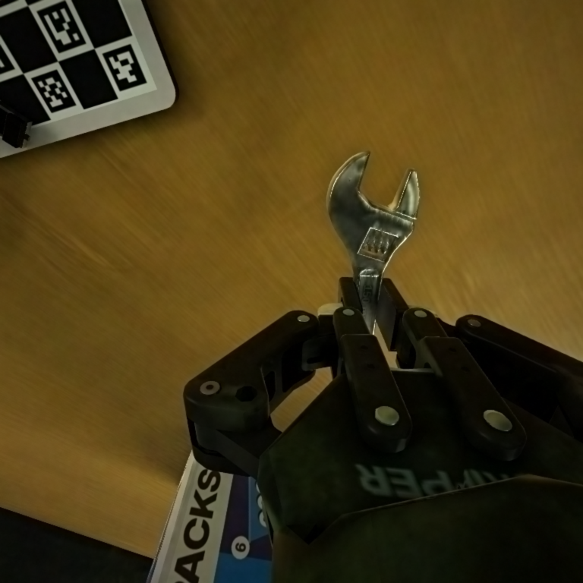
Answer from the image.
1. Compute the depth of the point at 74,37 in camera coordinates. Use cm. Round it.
14
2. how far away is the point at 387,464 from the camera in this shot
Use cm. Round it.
7
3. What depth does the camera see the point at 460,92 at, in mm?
154
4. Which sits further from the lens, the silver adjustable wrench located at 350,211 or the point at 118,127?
point at 118,127
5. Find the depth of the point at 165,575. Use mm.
238
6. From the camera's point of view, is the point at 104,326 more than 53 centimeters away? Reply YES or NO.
NO.
